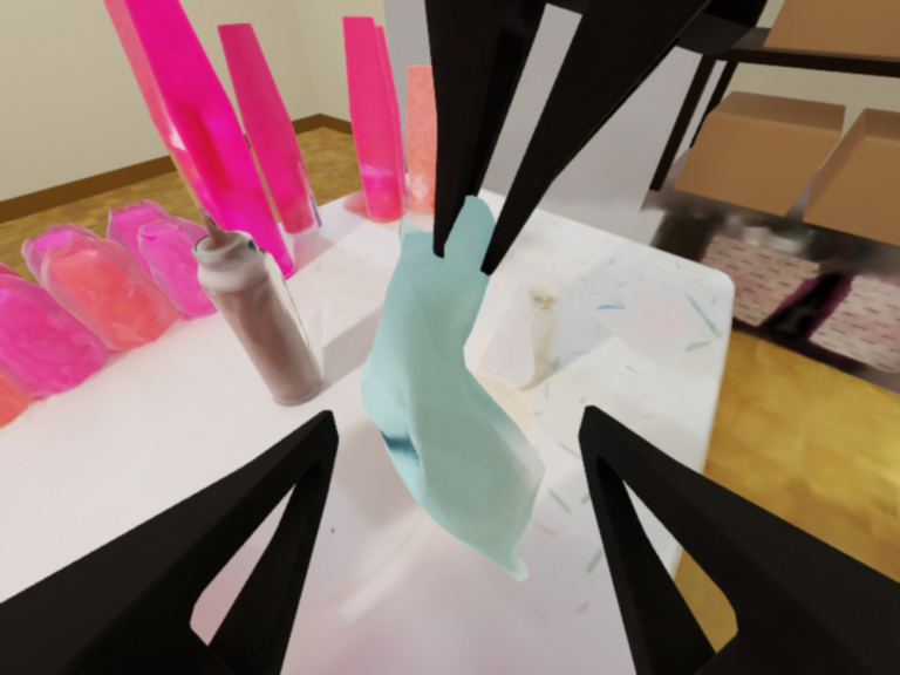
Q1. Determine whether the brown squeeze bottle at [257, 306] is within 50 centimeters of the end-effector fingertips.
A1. Yep.

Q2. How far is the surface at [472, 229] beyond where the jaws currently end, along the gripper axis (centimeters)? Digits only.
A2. 1.4

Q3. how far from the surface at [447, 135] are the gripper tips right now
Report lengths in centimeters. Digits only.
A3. 8.0

